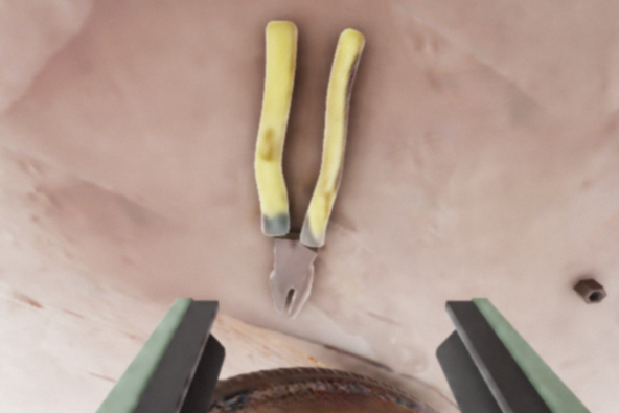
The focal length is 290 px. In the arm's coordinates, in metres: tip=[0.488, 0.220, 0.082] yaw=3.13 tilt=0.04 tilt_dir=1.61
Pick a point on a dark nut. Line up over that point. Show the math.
Dark nut: at (585, 292)
Going straight down, the gripper lands at: (320, 192)
Offset right in the picture ≈ 0.195 m
Offset up in the picture ≈ -0.085 m
Picture right, in the arm's axes = (cos(yaw), sin(yaw)) = (cos(3.13), sin(3.13)) = (-1.000, 0.012)
Picture up, in the arm's axes = (-sin(yaw), cos(yaw)) = (-0.012, -1.000)
Move = offset right × picture right + offset up × picture up = 0.195 × (-1.000, 0.012) + (-0.085) × (-0.012, -1.000) = (-0.194, 0.087) m
New position = tip + move = (0.488, 0.220) + (-0.194, 0.087) = (0.294, 0.307) m
Length of the move = √((-0.194)² + 0.087²) = 0.213 m
Lined up to begin with (within 0.02 m)? 0.213 ≥ 0.02, so no
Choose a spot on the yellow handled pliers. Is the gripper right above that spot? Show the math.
Yellow handled pliers: at (269, 150)
Going straight down, the gripper lands at: (320, 192)
Offset right in the picture ≈ -0.029 m
Offset up in the picture ≈ 0.028 m
Picture right, in the arm's axes = (cos(yaw), sin(yaw)) = (cos(3.13), sin(3.13)) = (-1.000, 0.012)
Picture up, in the arm's axes = (-sin(yaw), cos(yaw)) = (-0.012, -1.000)
Move = offset right × picture right + offset up × picture up = -0.029 × (-1.000, 0.012) + 0.028 × (-0.012, -1.000) = (0.029, -0.028) m
New position = tip + move = (0.488, 0.220) + (0.029, -0.028) = (0.517, 0.192) m
Length of the move = √(0.029² + (-0.028)²) = 0.040 m
Lined up (within 0.02 m)? 0.040 ≥ 0.02, so no
